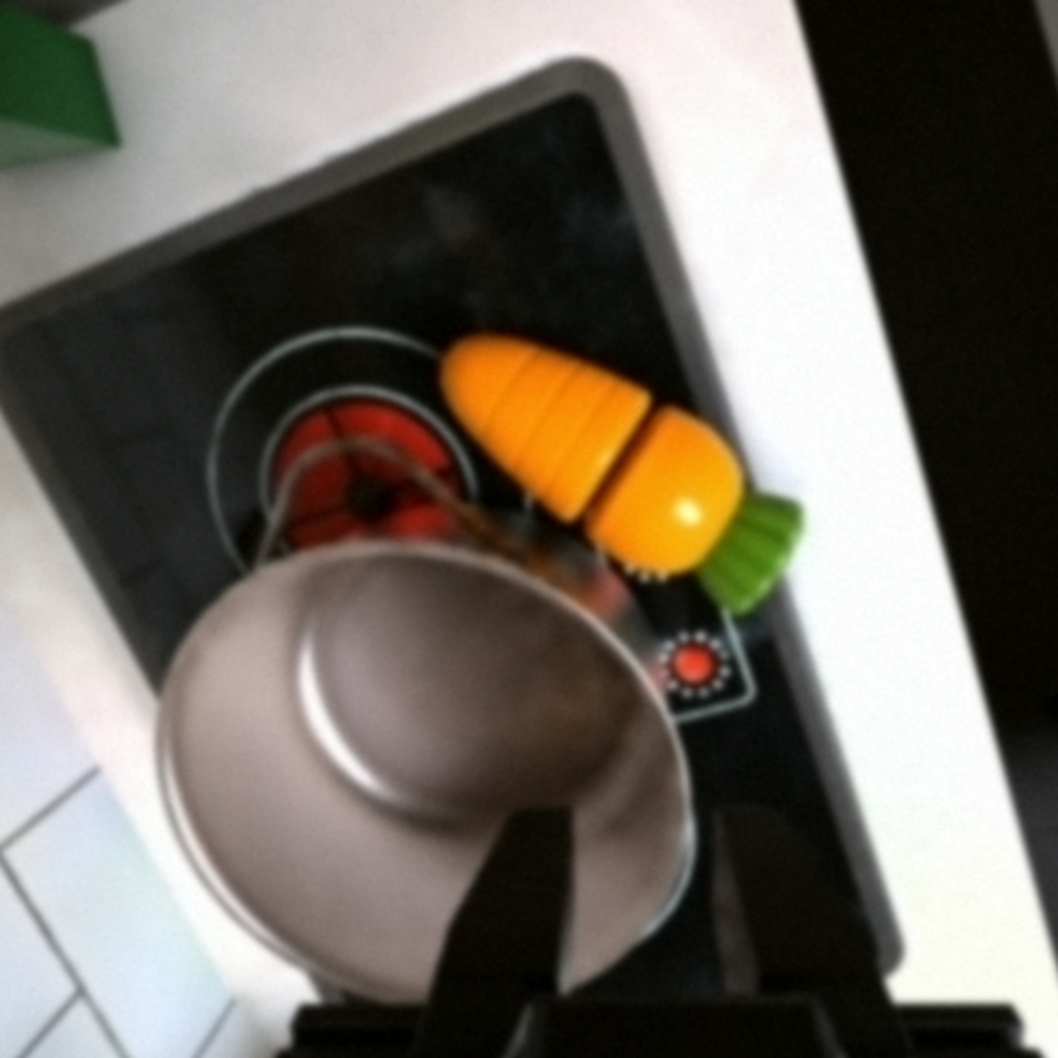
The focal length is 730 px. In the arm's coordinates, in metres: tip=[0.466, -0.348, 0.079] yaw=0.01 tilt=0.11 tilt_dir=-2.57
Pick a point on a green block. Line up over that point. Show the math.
Green block: at (41, 106)
Spot straight below the gripper: (655, 674)
Offset right in the picture ≈ -0.141 m
Offset up in the picture ≈ 0.144 m
Picture right, in the arm's axes = (cos(yaw), sin(yaw)) = (cos(0.01), sin(0.01)) = (1.000, 0.010)
Picture up, in the arm's axes = (-sin(yaw), cos(yaw)) = (-0.010, 1.000)
Move = offset right × picture right + offset up × picture up = -0.141 × (1.000, 0.010) + 0.144 × (-0.010, 1.000) = (-0.142, 0.143) m
Goal = tip + move = (0.466, -0.348) + (-0.142, 0.143) = (0.324, -0.205) m
Length of the move = √((-0.142)² + 0.143²) = 0.202 m
Lined up before the move (within 0.02 m)? 0.202 ≥ 0.02, so no
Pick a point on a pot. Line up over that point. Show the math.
Pot: at (336, 734)
Spot straight below the gripper: (655, 674)
Offset right in the picture ≈ -0.096 m
Offset up in the picture ≈ -0.026 m
Picture right, in the arm's axes = (cos(yaw), sin(yaw)) = (cos(0.01), sin(0.01)) = (1.000, 0.010)
Picture up, in the arm's axes = (-sin(yaw), cos(yaw)) = (-0.010, 1.000)
Move = offset right × picture right + offset up × picture up = -0.096 × (1.000, 0.010) + (-0.026) × (-0.010, 1.000) = (-0.096, -0.027) m
Goal = tip + move = (0.466, -0.348) + (-0.096, -0.027) = (0.370, -0.375) m
Length of the move = √((-0.096)² + (-0.027)²) = 0.100 m
Lined up before the move (within 0.02 m)? 0.100 ≥ 0.02, so no
